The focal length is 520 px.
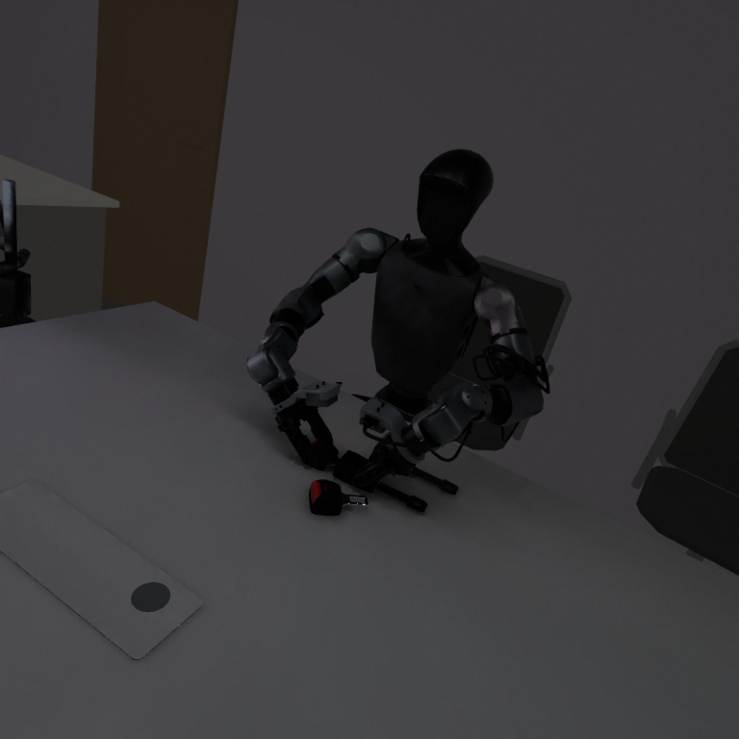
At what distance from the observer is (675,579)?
82.1 centimetres

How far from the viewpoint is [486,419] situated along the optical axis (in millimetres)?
805

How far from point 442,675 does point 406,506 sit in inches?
11.13

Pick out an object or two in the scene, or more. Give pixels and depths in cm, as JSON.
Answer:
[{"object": "white rectangular panel", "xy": [118, 599], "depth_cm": 54.5}, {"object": "black seat belt extender", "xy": [325, 458], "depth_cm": 83.9}, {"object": "black seat belt buckle", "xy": [353, 464], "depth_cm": 83.0}]

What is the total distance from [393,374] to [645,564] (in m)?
0.569

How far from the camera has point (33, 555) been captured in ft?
1.863

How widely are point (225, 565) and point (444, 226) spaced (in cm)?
63.2

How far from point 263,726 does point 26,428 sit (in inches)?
21.85

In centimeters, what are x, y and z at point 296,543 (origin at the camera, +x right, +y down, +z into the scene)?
(-9.7, 23.1, 68.7)

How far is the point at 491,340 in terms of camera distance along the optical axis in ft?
3.019

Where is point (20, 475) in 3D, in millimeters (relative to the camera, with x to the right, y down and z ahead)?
(-454, 139, 673)

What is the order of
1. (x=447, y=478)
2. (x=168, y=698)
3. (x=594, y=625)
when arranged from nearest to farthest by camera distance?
(x=168, y=698) → (x=594, y=625) → (x=447, y=478)

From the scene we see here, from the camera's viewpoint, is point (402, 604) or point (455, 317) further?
point (455, 317)

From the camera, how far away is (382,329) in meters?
1.059

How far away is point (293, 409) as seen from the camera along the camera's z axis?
32.88 inches

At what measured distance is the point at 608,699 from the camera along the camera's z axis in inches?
23.14

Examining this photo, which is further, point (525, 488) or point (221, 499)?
point (525, 488)

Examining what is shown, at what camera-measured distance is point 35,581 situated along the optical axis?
0.542 metres
